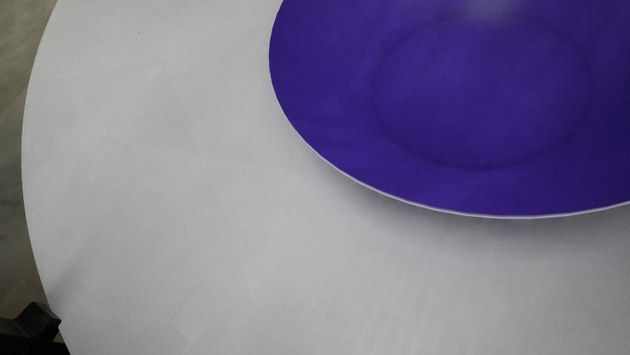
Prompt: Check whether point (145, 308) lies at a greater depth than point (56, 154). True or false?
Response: false

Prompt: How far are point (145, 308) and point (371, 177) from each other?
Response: approximately 5.5in

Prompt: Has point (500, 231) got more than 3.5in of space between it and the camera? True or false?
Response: true

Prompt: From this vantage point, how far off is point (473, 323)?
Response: approximately 6.5in

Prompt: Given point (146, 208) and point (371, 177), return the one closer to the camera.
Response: point (371, 177)

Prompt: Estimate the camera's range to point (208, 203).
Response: approximately 8.8in

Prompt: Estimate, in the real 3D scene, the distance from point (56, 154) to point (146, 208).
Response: approximately 4.1in

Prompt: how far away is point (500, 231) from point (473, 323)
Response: approximately 1.7in

